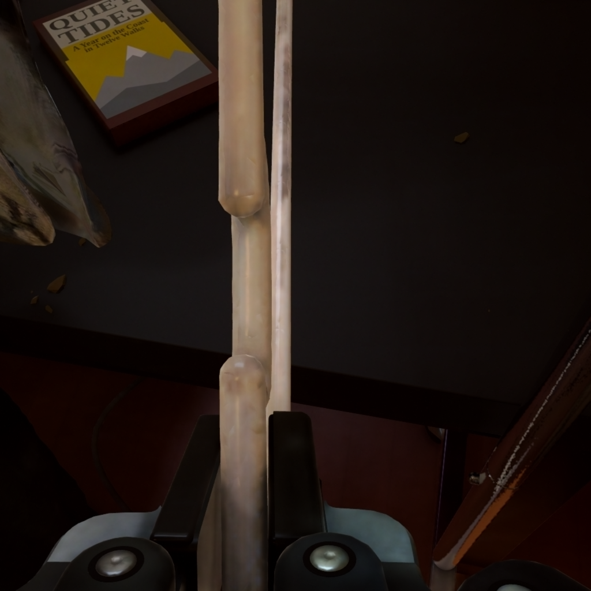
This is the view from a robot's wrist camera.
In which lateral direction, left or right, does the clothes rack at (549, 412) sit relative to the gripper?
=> right
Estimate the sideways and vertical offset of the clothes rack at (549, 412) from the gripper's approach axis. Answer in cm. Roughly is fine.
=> 13 to the right, then 7 down
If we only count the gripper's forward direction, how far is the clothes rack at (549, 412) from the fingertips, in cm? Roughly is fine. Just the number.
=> 17
